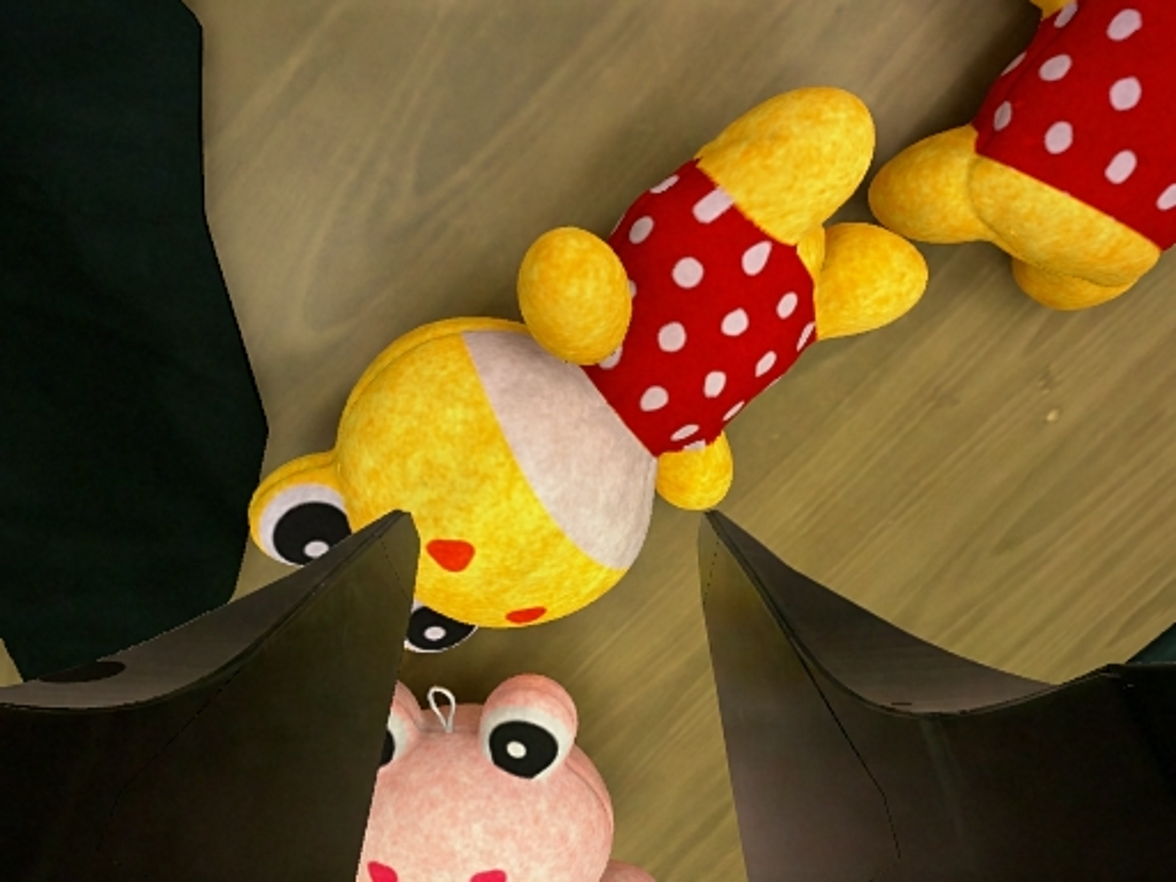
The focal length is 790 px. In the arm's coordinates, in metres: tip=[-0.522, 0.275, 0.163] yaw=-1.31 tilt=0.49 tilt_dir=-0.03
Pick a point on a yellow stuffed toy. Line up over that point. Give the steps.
Yellow stuffed toy: pixel (531, 458)
Going straight down, the gripper lands at: (522, 363)
Error right in the image ≈ 0.000 m
Error up in the image ≈ -0.021 m
Image right, in the arm's axes = (cos(yaw), sin(yaw)) = (cos(-1.31), sin(-1.31)) = (0.258, -0.966)
Image up, in the arm's axes = (-sin(yaw), cos(yaw)) = (0.966, 0.258)
Move = error right × image right + error up × image up = 0.000 × (0.258, -0.966) + (-0.021) × (0.966, 0.258) = (-0.020, -0.005) m
Goal = tip + move = (-0.522, 0.275) + (-0.020, -0.005) = (-0.542, 0.270) m
Length of the move = √((-0.020)² + (-0.005)²) = 0.021 m
Lined up to begin with (within 0.02 m)? 0.021 ≥ 0.02, so no
